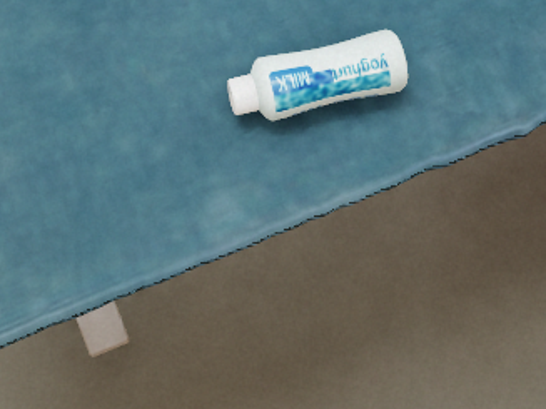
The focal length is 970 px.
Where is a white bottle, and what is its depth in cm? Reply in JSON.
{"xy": [301, 75], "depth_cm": 94.0}
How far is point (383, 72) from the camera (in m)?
0.95
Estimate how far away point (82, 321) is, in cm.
162.8
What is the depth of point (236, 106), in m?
0.95
